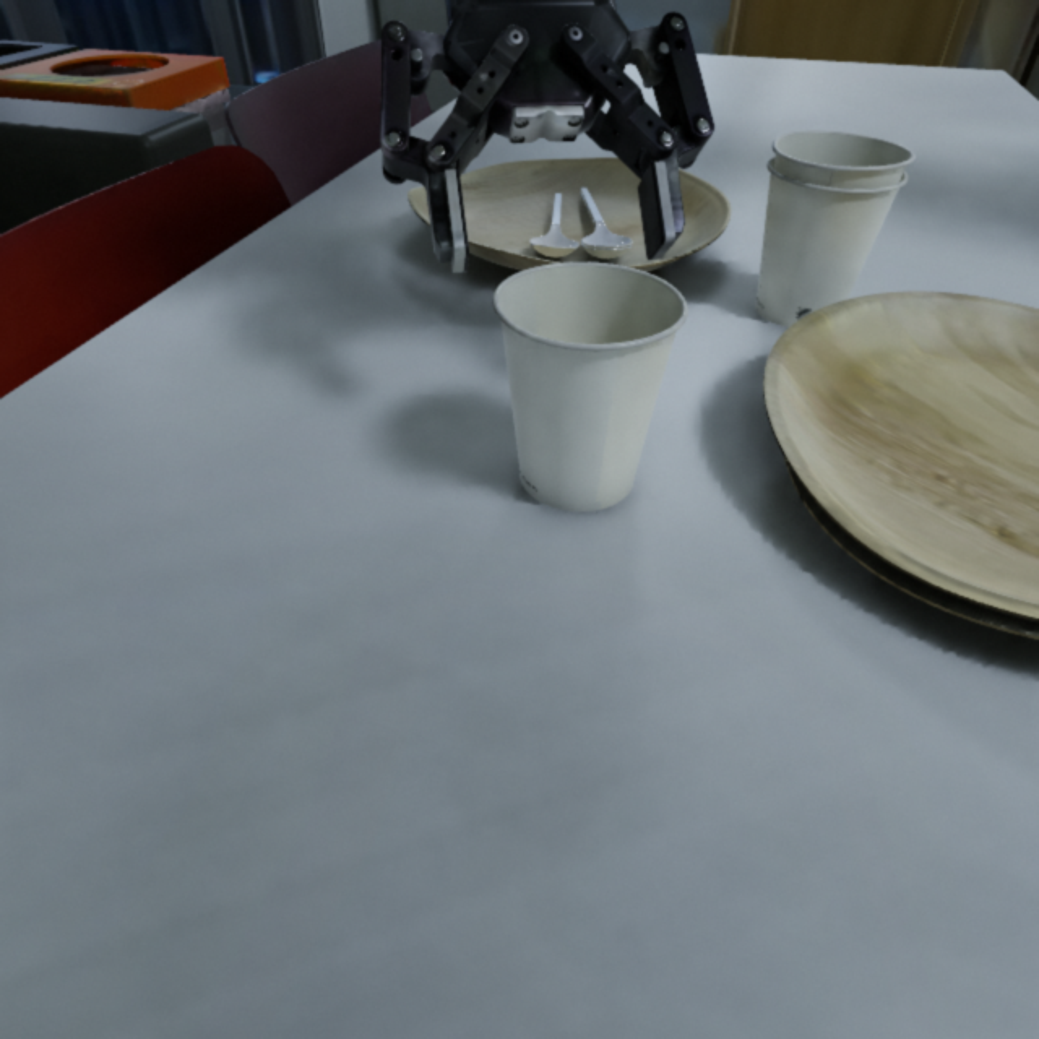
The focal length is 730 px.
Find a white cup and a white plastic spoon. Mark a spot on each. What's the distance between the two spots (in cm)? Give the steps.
White cup: pixel (557, 354), depth ≈ 27.4 cm
White plastic spoon: pixel (557, 242), depth ≈ 56.2 cm
Offset in the image plane ≈ 15.2 cm
Depth offset = 56.2 - 27.4 = 28.8 cm
Straight-line distance = √(offset in the image plane² + depth offset²) = √(15.2² + 28.8²) = 32.6 cm
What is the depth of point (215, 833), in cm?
22.1
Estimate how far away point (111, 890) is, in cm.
20.8
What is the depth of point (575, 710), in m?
0.254
